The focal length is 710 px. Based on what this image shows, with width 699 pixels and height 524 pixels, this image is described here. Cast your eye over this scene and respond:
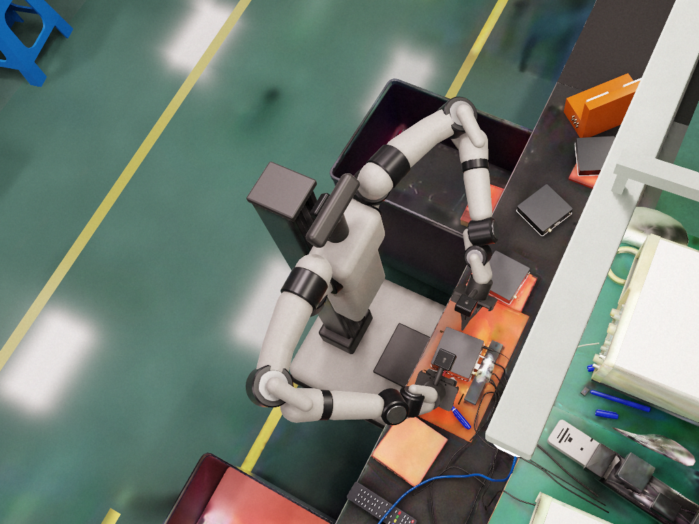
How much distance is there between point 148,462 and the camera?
8.676 feet

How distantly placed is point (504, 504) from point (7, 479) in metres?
2.062

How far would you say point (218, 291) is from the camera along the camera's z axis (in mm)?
2882

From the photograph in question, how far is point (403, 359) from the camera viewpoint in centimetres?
244.3

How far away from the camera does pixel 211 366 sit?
2.759 metres

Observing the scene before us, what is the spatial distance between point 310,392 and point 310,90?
203.3cm

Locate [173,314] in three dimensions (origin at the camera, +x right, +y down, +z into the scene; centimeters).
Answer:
(-71.8, 21.3, 287.4)

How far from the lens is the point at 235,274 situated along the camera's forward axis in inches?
114.25

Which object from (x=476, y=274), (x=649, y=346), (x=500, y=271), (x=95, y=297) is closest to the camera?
(x=649, y=346)

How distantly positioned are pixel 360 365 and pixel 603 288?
102.6cm

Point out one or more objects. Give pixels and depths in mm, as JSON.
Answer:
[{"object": "pale orange slab", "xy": [418, 454], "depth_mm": 1725}, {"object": "black remote control", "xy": [371, 501], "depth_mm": 1697}, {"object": "black bin", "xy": [213, 470], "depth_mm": 2246}]

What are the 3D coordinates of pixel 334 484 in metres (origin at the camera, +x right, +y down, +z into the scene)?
(-0.055, 0.791, 2.508)

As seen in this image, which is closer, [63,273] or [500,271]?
[500,271]

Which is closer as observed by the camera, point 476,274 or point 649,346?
point 649,346

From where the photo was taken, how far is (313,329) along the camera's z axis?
2.551 meters

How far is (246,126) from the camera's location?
319.2cm

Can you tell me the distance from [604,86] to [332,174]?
0.834 m

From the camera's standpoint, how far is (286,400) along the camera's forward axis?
4.717 feet
